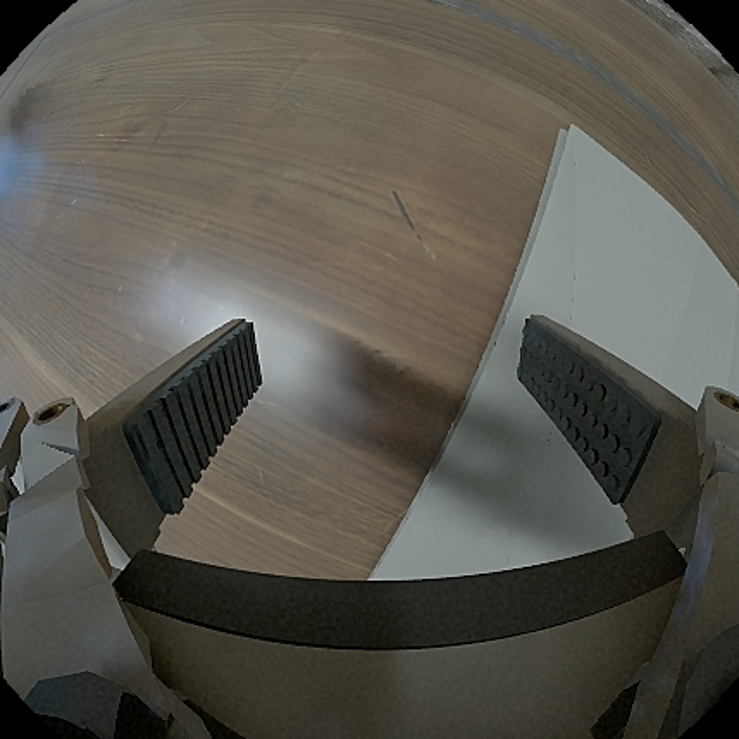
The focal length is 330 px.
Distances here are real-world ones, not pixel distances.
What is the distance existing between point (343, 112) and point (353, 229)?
71 millimetres

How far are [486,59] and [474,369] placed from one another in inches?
7.66

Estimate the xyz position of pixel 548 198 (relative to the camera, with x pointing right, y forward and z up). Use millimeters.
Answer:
(92, 135, 88)

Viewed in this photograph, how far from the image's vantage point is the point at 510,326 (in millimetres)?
134

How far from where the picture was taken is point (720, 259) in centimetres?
13.4

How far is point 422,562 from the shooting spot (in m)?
0.143

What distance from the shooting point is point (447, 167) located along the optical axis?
0.136 meters

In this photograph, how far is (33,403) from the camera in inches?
5.81

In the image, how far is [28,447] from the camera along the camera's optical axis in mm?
23

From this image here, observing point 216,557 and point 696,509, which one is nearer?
point 696,509

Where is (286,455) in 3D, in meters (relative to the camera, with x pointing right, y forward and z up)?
(-0.039, 0.147, -0.040)

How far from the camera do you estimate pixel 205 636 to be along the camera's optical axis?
0.014 meters

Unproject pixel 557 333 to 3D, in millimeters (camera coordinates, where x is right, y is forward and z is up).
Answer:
(46, 71, 9)

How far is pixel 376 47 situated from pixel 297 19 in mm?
69

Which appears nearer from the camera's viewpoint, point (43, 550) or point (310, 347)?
point (43, 550)

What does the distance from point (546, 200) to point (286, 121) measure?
141mm

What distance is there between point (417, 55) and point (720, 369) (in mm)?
287

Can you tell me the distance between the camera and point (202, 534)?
151 millimetres

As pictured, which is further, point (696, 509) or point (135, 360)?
point (135, 360)

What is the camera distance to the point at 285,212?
0.139m

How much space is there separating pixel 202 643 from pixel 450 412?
139mm
